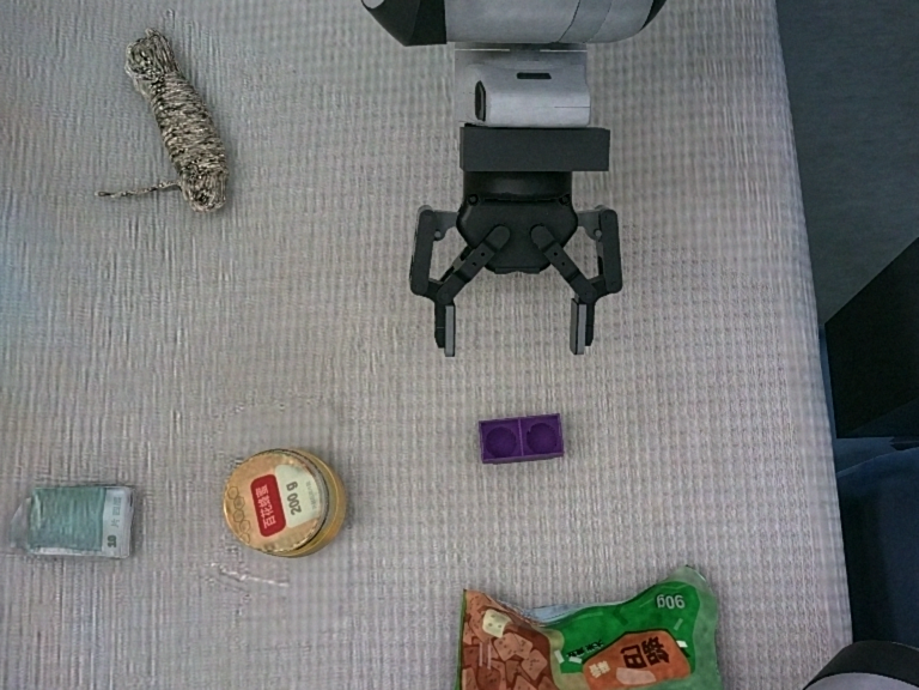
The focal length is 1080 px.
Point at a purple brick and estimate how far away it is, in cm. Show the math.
Location: (522, 431)
Opposite edges: (480, 443), (562, 435)
Size in the image = sqrt((562 - 480)^2 + (443 - 435)^2) = 82 px
Actual size: about 6.4 cm
Depth = focal length * actual size / size in the image = 1080 * 6.4 / 82 = 84.3 cm
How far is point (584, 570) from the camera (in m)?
0.835
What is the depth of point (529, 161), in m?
0.658
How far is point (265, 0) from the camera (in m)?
0.965
